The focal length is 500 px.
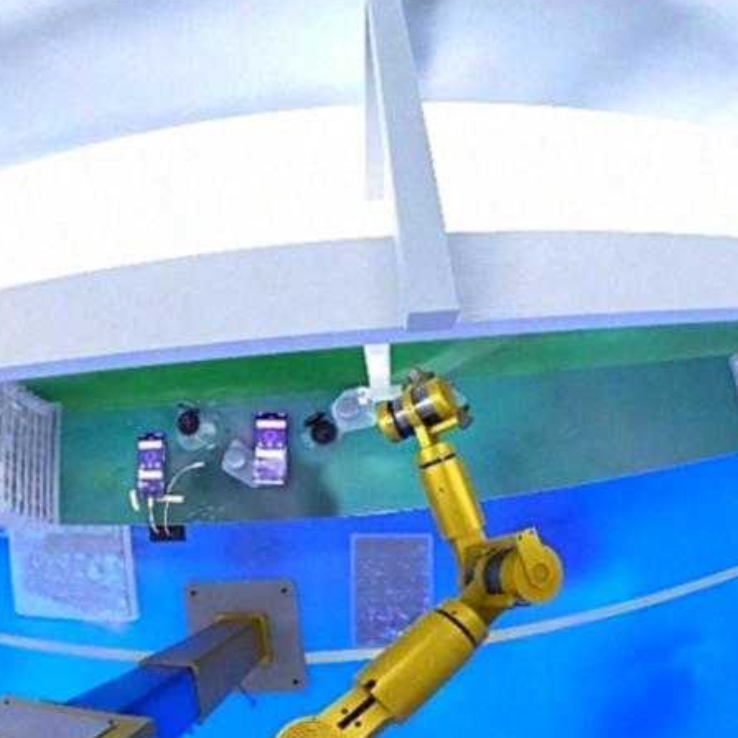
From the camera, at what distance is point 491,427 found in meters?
1.145

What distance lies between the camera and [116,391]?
118.1 centimetres

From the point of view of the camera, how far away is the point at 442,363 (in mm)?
1197

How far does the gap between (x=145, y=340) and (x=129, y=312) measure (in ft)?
0.089

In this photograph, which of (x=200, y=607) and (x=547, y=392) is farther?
(x=200, y=607)

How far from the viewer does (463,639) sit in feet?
1.664

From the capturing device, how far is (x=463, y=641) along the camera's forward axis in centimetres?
50.6

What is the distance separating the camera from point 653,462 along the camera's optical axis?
1.107 metres

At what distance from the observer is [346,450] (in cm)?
113.2

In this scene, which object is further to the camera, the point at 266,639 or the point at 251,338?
the point at 266,639

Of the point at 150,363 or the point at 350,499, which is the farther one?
the point at 350,499

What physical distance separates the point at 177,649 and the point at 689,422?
1.481 meters

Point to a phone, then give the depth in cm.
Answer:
(274, 434), 113.4 cm

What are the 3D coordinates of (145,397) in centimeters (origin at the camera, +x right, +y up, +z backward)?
(-55.9, -7.1, -117.5)

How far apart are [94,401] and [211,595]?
927 millimetres

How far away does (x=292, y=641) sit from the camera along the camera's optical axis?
1.640m

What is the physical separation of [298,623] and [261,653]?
0.598 ft

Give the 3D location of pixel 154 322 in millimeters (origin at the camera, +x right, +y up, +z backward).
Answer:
(-146, 32, -319)
